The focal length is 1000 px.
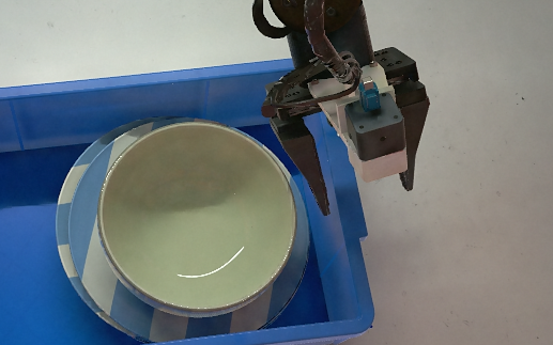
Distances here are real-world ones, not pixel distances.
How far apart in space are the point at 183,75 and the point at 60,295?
8.45 inches

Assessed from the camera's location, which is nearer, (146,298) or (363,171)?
(363,171)

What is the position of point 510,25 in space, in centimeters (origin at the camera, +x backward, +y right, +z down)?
(-101.2, 23.0, -14.5)

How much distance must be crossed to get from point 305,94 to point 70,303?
0.293 m

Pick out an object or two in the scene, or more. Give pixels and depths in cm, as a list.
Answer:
- light green bowl (185, 203): 83.5 cm

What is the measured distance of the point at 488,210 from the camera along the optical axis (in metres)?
0.930

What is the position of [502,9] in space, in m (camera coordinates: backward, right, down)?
(-1.018, 0.223, -0.161)

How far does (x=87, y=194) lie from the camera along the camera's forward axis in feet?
2.716

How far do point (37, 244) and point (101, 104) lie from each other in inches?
5.31

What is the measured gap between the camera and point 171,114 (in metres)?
0.881

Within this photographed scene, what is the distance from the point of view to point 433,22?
1002 millimetres

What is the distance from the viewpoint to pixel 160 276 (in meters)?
0.805

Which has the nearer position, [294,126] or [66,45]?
[294,126]

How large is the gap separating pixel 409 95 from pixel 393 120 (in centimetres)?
8.6

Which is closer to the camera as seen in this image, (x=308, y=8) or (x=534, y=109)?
(x=308, y=8)

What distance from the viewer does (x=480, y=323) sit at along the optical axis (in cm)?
88.7

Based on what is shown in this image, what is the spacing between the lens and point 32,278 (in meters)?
0.845

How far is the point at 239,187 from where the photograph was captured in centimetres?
83.5
